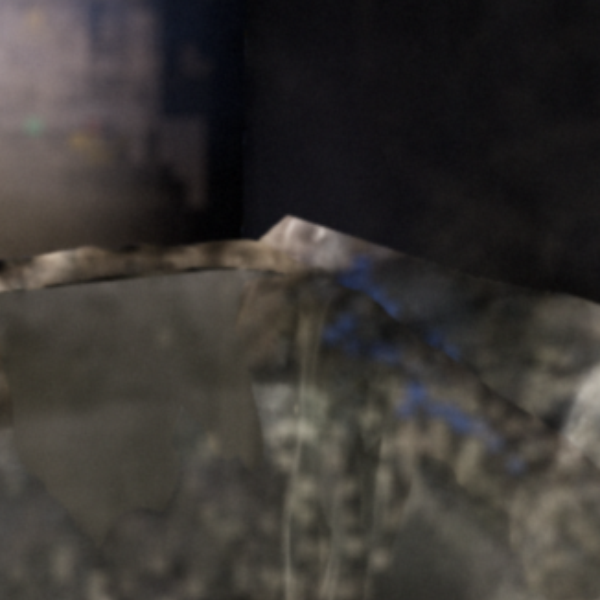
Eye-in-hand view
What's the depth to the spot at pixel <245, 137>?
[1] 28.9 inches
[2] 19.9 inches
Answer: 1
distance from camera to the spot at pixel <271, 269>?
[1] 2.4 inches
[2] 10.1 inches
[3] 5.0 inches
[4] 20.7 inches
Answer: 4
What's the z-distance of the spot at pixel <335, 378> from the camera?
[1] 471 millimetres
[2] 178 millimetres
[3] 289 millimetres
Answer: 1
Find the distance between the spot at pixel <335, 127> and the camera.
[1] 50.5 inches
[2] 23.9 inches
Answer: 2
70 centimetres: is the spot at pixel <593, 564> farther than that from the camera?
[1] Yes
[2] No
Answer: 2
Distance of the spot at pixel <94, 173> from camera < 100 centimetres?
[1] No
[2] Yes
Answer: 2
